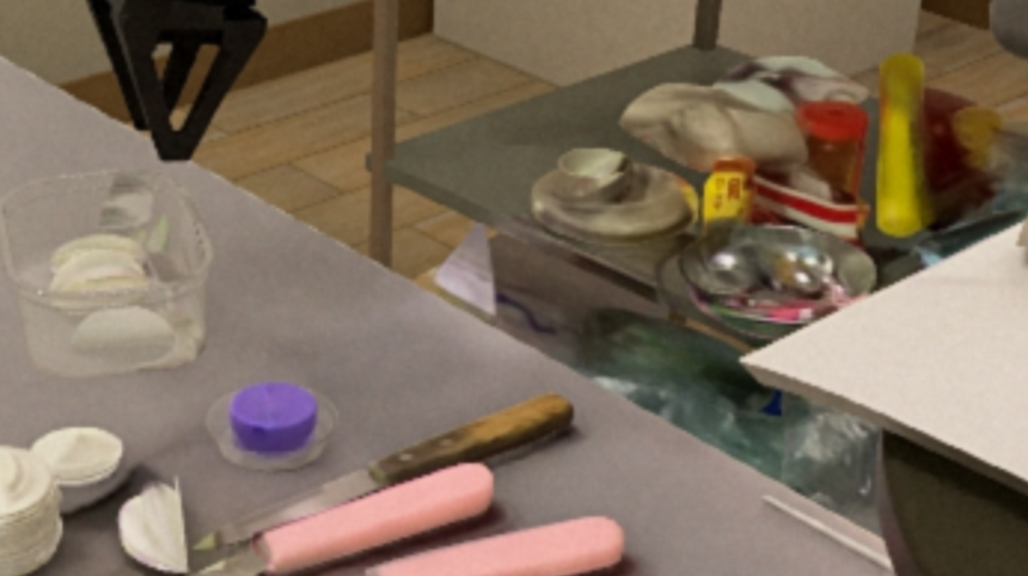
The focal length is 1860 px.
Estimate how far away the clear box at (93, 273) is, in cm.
88.9
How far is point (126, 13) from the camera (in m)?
0.809
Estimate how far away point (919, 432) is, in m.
0.367
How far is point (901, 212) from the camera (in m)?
1.807
